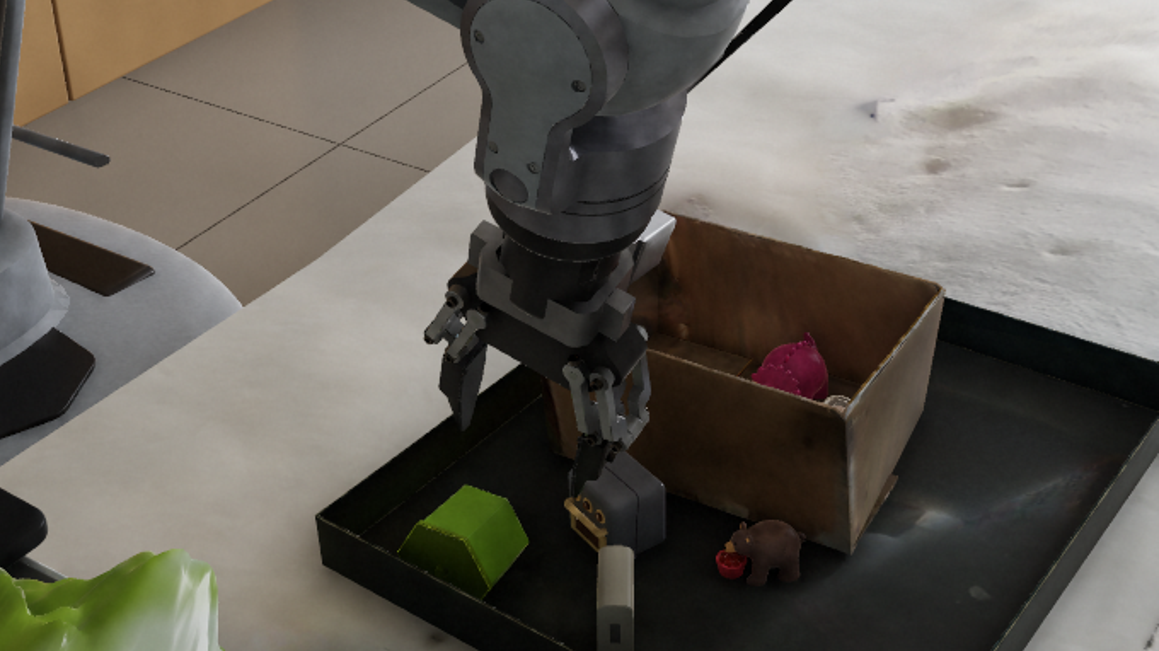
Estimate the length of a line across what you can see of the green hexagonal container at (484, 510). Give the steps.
True size ≈ 4.6 cm
Edges: (451, 497), (516, 557)
Size in pixels = √((516 − 451)² + (557 − 497)²) = 88 px
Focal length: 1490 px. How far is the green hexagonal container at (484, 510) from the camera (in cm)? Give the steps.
Depth = focal length × true size / size in pixels = 1490 × 4.6 / 88 = 77.9 cm
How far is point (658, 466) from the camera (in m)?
0.845
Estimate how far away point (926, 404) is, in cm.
91.5
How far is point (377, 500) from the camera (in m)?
0.840
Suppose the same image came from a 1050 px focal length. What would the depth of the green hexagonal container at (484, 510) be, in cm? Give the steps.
Depth = focal length × true size / size in pixels = 1050 × 4.6 / 88 = 54.9 cm
